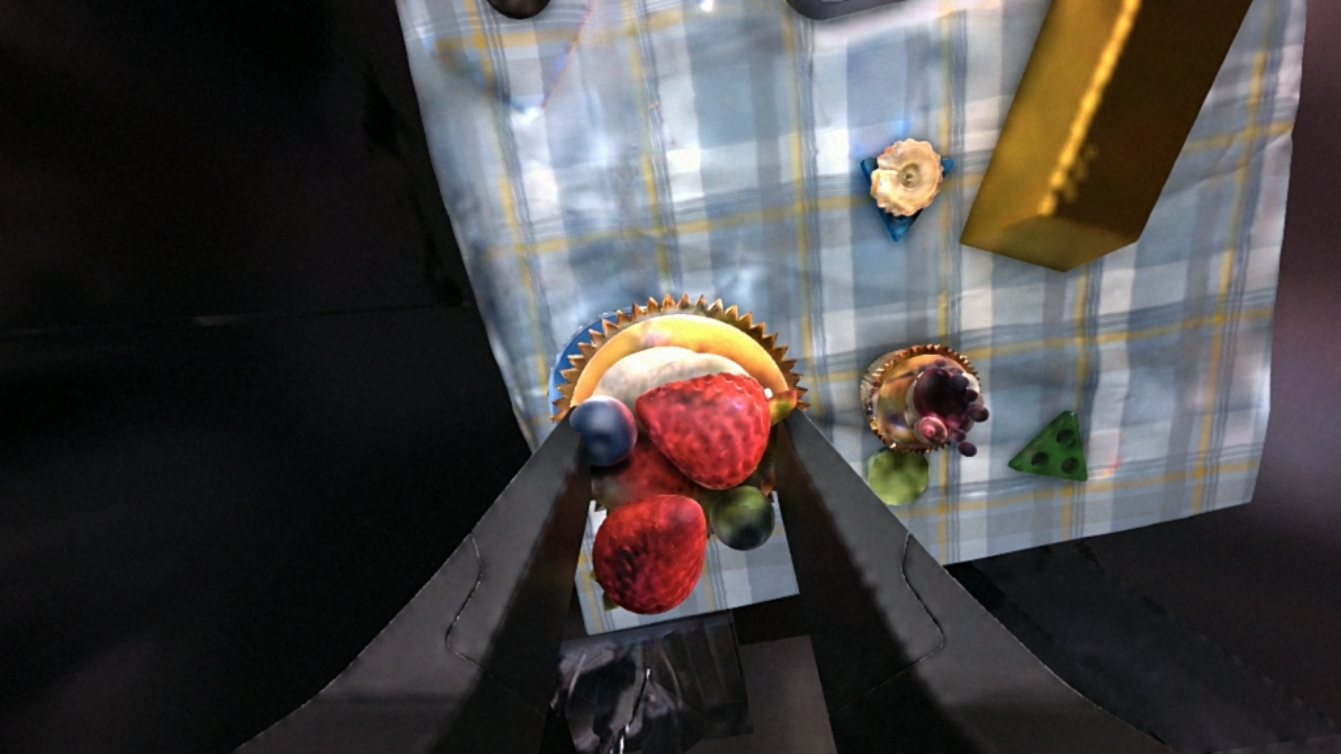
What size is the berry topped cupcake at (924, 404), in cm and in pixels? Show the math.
True size ≈ 6.8 cm
Edge pixels: (923, 454), (926, 345)
Size in pixels = √((926 − 923)² + (454 − 345)²) = 109 px
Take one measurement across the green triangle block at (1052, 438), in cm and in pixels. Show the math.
True size ≈ 4.1 cm
Edge pixels: (1047, 475), (1056, 417)
Size in pixels = √((1056 − 1047)² + (475 − 417)²) = 59 px
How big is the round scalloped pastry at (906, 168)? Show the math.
True size ≈ 4.1 cm
Edge pixels: (906, 140), (906, 215)
Size in pixels = 215 − 140 = 75 px
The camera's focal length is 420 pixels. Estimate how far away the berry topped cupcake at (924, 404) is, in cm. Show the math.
Depth = focal length × true size ÷ size in pixels = 420 × 6.8 ÷ 109 = 26.2 cm
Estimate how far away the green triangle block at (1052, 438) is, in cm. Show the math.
Depth = focal length × true size ÷ size in pixels = 420 × 4.1 ÷ 59 = 29.2 cm
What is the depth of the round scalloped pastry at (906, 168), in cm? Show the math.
Depth = focal length × true size ÷ size in pixels = 420 × 4.1 ÷ 75 = 23.0 cm
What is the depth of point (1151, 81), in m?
0.204
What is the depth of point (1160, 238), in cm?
26.2
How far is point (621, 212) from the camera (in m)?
0.260
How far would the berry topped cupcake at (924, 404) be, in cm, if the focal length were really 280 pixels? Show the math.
Depth = focal length × true size ÷ size in pixels = 280 × 6.8 ÷ 109 = 17.5 cm
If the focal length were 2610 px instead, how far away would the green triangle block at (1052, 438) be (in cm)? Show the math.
Depth = focal length × true size ÷ size in pixels = 2610 × 4.1 ÷ 59 = 181.4 cm
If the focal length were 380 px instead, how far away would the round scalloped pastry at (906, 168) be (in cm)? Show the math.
Depth = focal length × true size ÷ size in pixels = 380 × 4.1 ÷ 75 = 20.8 cm
